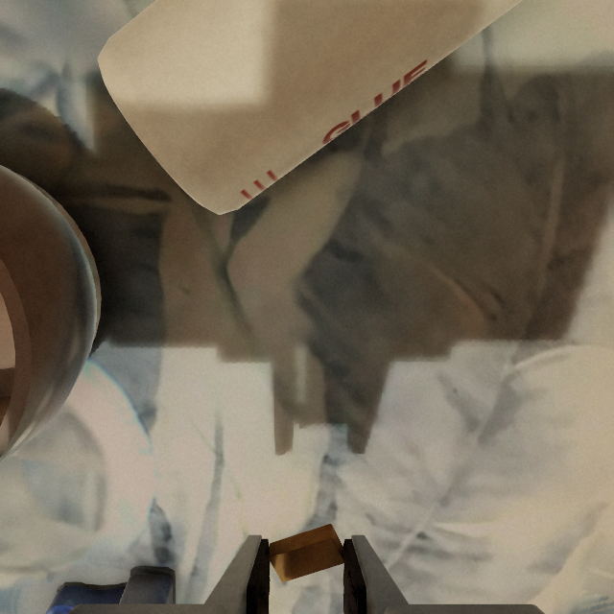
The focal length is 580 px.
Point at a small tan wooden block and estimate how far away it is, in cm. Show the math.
Position in the image: (314, 546)
Edge pixels: (271, 564), (340, 542)
Apparent size = sqrt((340 - 271)^2 + (564 - 542)^2) = 72 px
Actual size: about 2.1 cm
Distance = focal length * actual size / apparent size = 580 * 2.1 / 72 = 16.9 cm
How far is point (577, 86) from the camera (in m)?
0.209
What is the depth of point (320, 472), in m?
0.242
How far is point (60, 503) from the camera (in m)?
0.242
